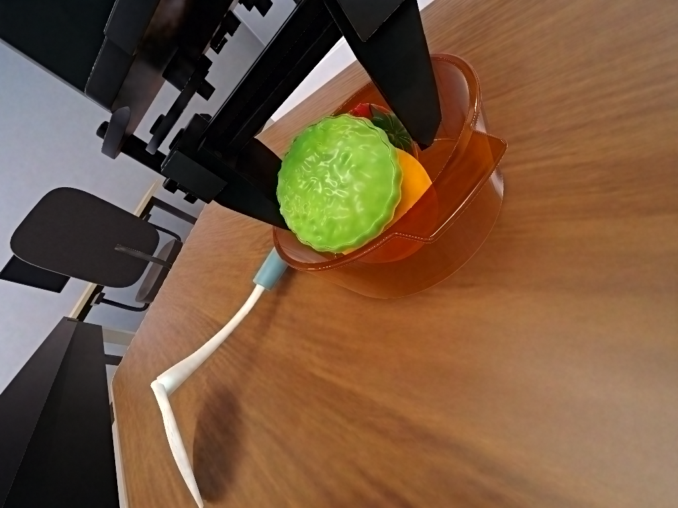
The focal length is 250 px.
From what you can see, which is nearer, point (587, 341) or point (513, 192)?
point (587, 341)

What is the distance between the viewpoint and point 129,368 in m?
0.302

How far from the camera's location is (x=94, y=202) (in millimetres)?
1456

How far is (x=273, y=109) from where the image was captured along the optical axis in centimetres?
7.1

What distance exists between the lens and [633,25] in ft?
0.269

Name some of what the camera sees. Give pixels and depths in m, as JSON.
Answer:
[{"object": "white kitchen utensil", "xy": [166, 384], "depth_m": 0.112}]

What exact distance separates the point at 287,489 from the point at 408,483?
5.1 cm

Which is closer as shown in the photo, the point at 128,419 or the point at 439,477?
the point at 439,477

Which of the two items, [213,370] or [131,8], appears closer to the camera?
[131,8]

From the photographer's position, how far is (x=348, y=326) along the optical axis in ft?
0.351

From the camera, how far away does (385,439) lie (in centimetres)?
7.8

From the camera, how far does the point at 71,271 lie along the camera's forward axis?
53.25 inches

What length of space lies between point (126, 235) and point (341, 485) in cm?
199.0

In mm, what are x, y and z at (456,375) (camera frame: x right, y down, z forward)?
(34, 35, 73)

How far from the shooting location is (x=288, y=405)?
0.111m

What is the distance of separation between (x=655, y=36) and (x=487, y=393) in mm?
117

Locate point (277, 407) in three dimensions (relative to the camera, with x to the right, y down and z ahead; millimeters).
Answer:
(-28, 70, 115)

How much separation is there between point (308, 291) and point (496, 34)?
158mm
